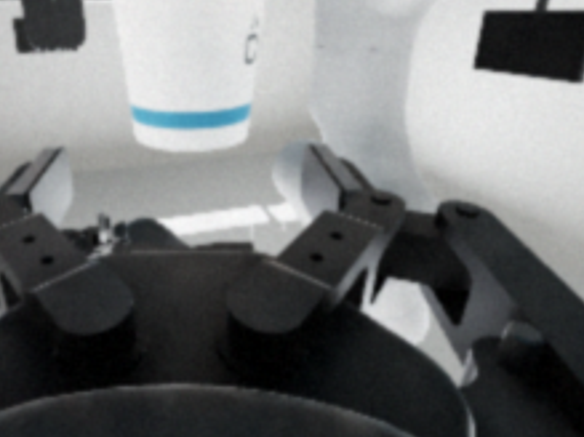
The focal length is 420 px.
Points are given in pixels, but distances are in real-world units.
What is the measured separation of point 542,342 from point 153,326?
6.2 centimetres

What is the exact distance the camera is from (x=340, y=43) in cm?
45.2

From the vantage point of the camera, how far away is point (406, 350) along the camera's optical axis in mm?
76

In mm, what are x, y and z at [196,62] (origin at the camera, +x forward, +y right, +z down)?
(139, -36, -58)

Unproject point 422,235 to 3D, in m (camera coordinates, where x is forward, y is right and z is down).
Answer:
(0.113, 0.028, 0.002)

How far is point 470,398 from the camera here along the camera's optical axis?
0.259ft

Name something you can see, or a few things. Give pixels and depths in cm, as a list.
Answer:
- white paper cup (198, 97): 14.7 cm

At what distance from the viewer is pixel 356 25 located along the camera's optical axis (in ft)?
1.437

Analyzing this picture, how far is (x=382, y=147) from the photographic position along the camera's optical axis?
490mm

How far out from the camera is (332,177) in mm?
127

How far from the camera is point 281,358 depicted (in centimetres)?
6.5

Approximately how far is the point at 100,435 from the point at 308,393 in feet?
0.135

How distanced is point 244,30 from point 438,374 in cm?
12.3

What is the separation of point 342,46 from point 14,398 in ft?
1.511

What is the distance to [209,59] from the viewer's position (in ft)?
0.462
